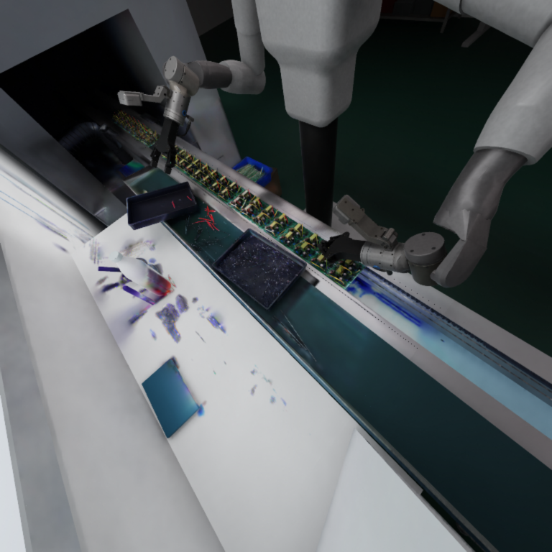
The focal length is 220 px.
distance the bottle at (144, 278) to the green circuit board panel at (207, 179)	48.1 cm
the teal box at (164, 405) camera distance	59.7 cm
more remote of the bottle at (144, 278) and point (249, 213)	point (249, 213)
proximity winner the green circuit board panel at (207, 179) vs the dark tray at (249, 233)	the dark tray
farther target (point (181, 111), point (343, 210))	point (181, 111)
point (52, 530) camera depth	27.7 cm
